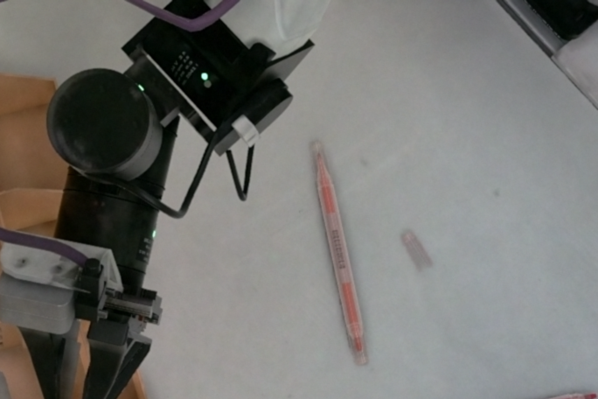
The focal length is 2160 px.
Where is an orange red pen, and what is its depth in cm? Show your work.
Location: (332, 206)
Edges: (325, 184), (354, 323)
Span in pixels = sqrt((354 - 325)^2 + (323 - 184)^2) = 142 px
Real span ≈ 9.7 cm
Depth = focal length * real span / span in pixels = 2160 * 9.7 / 142 = 147.5 cm
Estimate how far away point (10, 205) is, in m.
1.39
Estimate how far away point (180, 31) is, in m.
1.22
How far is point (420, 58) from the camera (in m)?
1.48
